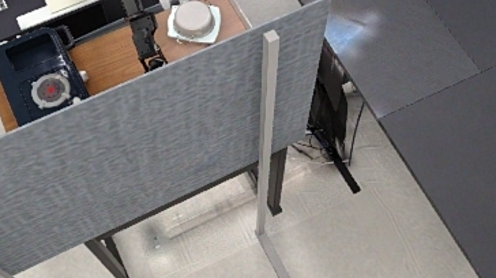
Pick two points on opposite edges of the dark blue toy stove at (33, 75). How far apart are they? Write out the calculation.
Physical size ≈ 16.1 cm
Edge pixels: (2, 88), (71, 60)
Apparent size = sqrt((71 - 2)^2 + (88 - 60)^2) = 74 px
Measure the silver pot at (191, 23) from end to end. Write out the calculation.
Physical size ≈ 9.6 cm
Edge pixels: (174, 29), (211, 11)
Apparent size = sqrt((211 - 174)^2 + (29 - 11)^2) = 41 px
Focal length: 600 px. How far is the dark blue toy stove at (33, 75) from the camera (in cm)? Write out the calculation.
Distance from the camera = focal length * physical size / apparent size = 600 * 16.1 / 74 = 130.5 cm
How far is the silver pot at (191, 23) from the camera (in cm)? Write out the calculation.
Distance from the camera = focal length * physical size / apparent size = 600 * 9.6 / 41 = 140.5 cm
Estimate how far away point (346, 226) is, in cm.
190.3
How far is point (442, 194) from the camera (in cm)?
117.7
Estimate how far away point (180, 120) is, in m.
1.043
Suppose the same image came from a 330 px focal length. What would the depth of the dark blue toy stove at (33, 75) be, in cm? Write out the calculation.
Distance from the camera = focal length * physical size / apparent size = 330 * 16.1 / 74 = 71.8 cm
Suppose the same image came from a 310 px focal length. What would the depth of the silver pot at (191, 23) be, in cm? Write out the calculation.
Distance from the camera = focal length * physical size / apparent size = 310 * 9.6 / 41 = 72.6 cm
